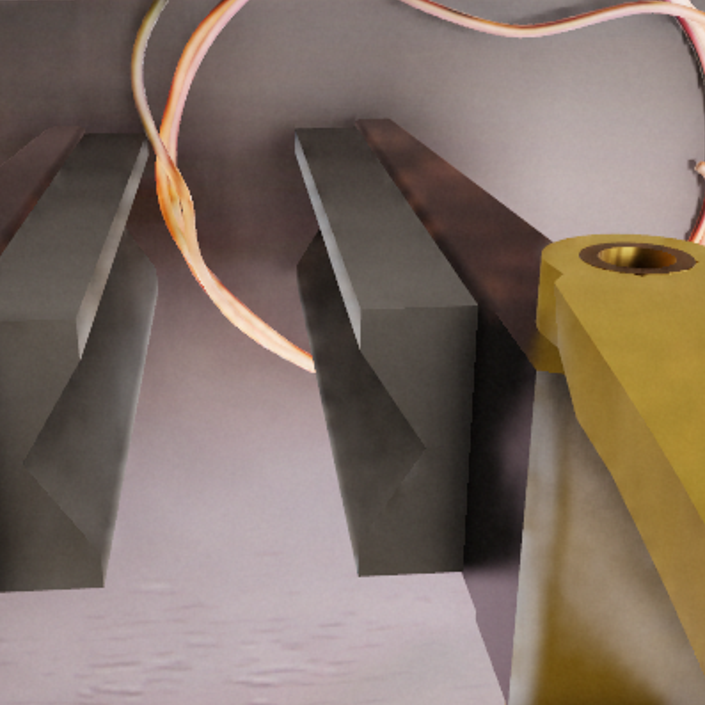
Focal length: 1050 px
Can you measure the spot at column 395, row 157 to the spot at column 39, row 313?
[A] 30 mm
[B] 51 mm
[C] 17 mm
[B] 51 mm
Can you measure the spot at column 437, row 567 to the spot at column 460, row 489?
6 mm.
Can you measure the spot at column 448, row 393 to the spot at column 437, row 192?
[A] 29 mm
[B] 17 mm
[A] 29 mm
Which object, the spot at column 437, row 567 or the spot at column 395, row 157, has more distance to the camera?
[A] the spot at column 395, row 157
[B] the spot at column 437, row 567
[A] the spot at column 395, row 157
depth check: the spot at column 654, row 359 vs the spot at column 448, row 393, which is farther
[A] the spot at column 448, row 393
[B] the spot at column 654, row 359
[A] the spot at column 448, row 393
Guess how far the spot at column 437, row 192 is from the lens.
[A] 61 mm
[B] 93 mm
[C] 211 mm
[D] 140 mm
[B] 93 mm
